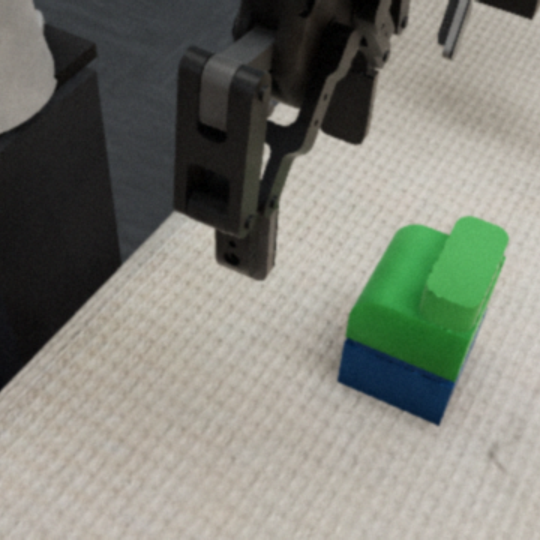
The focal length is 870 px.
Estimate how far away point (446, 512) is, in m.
0.45
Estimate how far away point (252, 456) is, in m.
0.46
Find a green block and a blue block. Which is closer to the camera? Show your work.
Green block: at (432, 317), depth ≈ 42.5 cm
Blue block: at (405, 389), depth ≈ 47.3 cm
Compare the depths: 42.5 < 47.3
Answer: green block
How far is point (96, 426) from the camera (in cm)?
46.1
